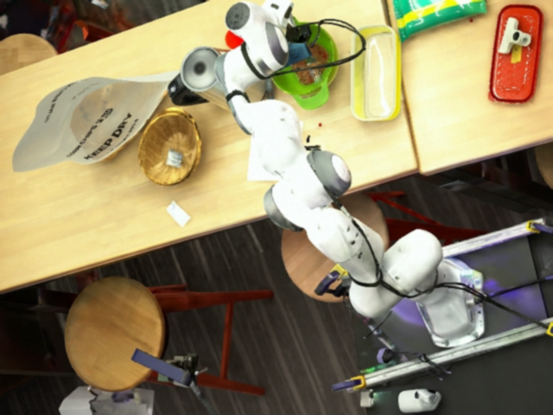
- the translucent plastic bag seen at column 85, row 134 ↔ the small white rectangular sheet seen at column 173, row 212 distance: 33 cm.
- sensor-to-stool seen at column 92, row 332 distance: 511 cm.
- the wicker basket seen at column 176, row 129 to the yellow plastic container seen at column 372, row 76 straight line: 55 cm.
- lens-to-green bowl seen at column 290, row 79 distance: 454 cm.
